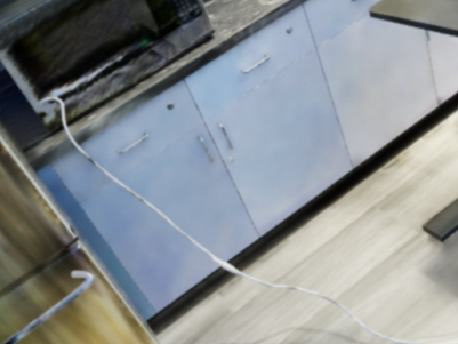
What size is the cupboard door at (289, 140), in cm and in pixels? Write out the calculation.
Actual size ≈ 48.3 cm
Edges: (232, 179), (335, 111)
Size in pixels = √((335 − 232)² + (179 − 111)²) = 123 px
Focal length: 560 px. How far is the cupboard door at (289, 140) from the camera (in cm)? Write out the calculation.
Depth = focal length × actual size ÷ size in pixels = 560 × 48.3 ÷ 123 = 219.9 cm
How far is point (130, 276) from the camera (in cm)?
194.7
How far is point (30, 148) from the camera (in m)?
1.68
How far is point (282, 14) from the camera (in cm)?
182.9
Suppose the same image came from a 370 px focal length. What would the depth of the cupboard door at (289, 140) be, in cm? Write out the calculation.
Depth = focal length × actual size ÷ size in pixels = 370 × 48.3 ÷ 123 = 145.3 cm
